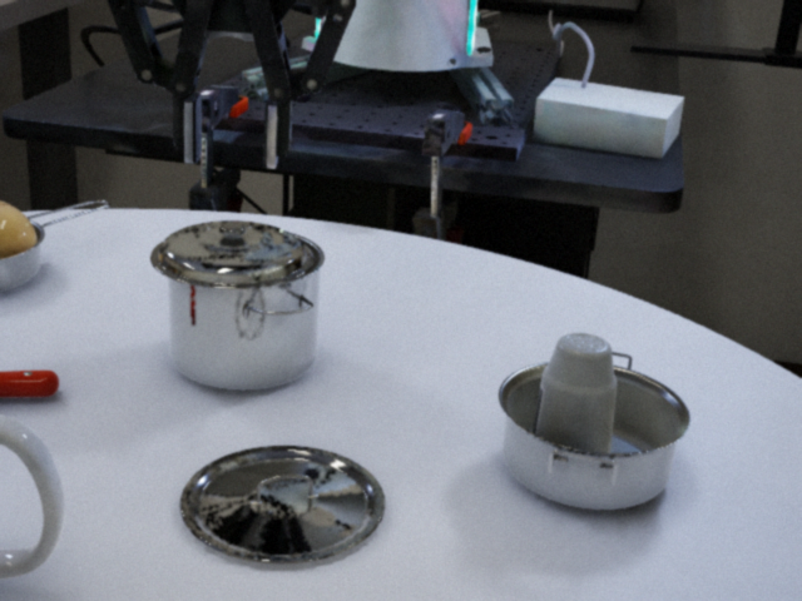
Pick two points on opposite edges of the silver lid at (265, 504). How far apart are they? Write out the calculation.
Physical size ≈ 10.0 cm
Endpoints: (179, 504), (385, 504)
Size in the image = 385 − 179 = 206 px
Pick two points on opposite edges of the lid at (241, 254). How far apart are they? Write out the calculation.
Physical size ≈ 9.5 cm
Endpoints: (150, 254), (312, 254)
Size in the image = 312 − 150 = 162 px
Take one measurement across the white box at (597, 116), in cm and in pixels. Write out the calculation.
Physical size ≈ 13.7 cm
Endpoints: (535, 108), (678, 127)
Size in the image = √((678 − 535)² + (127 − 108)²) = 144 px
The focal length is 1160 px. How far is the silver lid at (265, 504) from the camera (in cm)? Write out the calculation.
Distance = focal length × physical size / size in the image = 1160 × 10.0 / 206 = 56.3 cm
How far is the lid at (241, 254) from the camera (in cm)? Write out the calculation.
Distance = focal length × physical size / size in the image = 1160 × 9.5 / 162 = 68.0 cm
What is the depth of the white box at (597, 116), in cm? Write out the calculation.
Distance = focal length × physical size / size in the image = 1160 × 13.7 / 144 = 110.4 cm
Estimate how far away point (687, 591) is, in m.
0.53
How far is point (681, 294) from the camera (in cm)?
220.4
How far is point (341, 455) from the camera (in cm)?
61.8
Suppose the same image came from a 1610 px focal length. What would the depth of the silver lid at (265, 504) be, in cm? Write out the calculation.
Distance = focal length × physical size / size in the image = 1610 × 10.0 / 206 = 78.2 cm
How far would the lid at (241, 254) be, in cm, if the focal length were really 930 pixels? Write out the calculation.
Distance = focal length × physical size / size in the image = 930 × 9.5 / 162 = 54.5 cm
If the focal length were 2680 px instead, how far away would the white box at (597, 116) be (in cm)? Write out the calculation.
Distance = focal length × physical size / size in the image = 2680 × 13.7 / 144 = 255.0 cm
